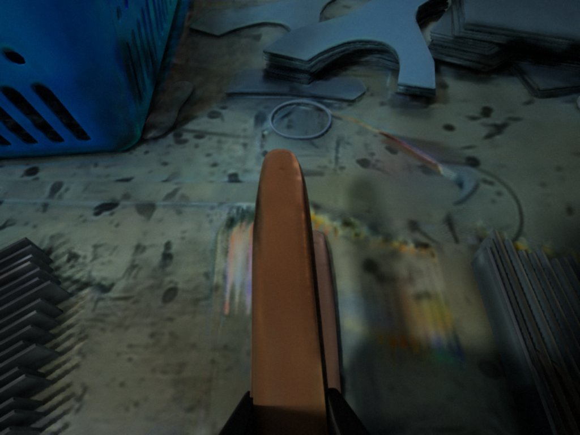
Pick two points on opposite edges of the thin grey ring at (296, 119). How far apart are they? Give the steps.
Actual span: about 5.0 cm
Opposite edges: (269, 119), (331, 119)
Span in pixels = 331 - 269 = 62 px
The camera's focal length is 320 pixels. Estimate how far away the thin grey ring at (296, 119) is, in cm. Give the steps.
Depth = focal length * actual span / span in pixels = 320 * 5.0 / 62 = 25.8 cm
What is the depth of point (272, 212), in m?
0.12
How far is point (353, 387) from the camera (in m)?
0.15
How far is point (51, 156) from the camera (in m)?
0.24
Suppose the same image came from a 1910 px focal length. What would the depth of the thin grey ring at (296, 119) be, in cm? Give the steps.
Depth = focal length * actual span / span in pixels = 1910 * 5.0 / 62 = 154.0 cm
